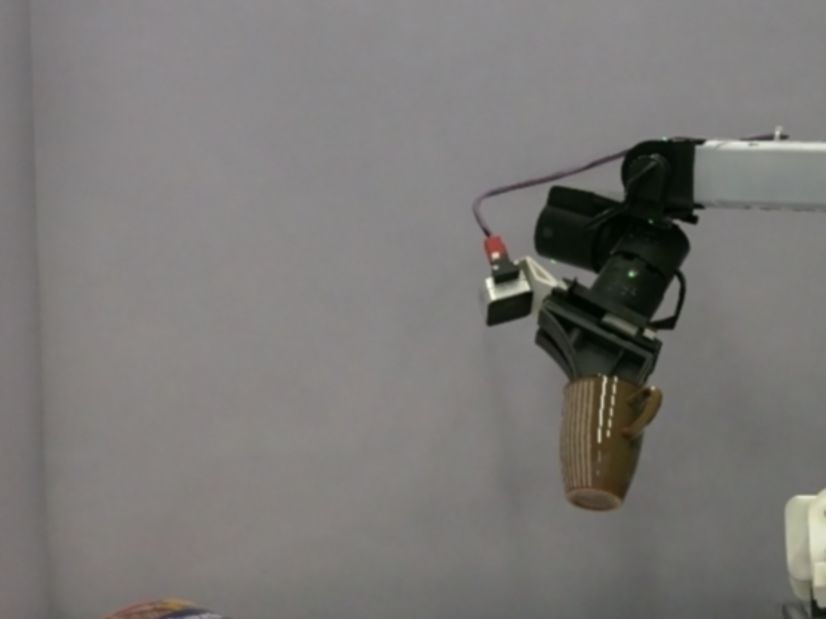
**Set the gripper width for the brown mug at (587, 450): how wide is it in centimetres? Return JSON.**
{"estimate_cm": 6.3}

**What is the longest measurement of the brown mug at (587, 450) in centimetres? Return JSON.**
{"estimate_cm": 10.0}

